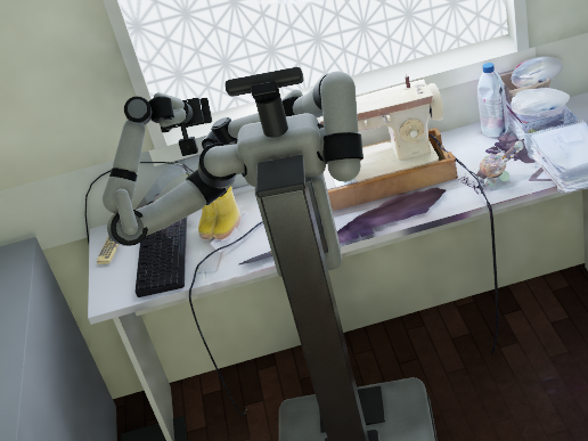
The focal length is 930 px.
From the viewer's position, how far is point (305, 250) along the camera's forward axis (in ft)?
7.087

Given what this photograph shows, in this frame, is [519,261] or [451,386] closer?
[451,386]

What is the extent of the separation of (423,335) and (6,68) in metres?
1.668

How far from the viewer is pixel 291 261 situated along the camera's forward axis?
7.148 feet

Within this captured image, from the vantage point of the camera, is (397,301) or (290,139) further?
(397,301)

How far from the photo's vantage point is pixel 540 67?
2.882m

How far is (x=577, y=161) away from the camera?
2629 millimetres

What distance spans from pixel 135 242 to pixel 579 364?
1.624 m

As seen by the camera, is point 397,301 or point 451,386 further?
point 397,301

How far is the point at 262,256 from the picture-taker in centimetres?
266.4

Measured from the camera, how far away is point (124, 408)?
336.6 centimetres

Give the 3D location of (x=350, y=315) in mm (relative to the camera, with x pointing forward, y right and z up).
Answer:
(3396, 207, -347)

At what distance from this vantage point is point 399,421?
2.788 meters

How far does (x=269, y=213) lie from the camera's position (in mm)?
2099

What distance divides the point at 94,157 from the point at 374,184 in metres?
0.860

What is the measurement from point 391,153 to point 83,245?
1038 millimetres

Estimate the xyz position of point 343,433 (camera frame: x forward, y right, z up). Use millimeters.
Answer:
(2524, 135, -581)
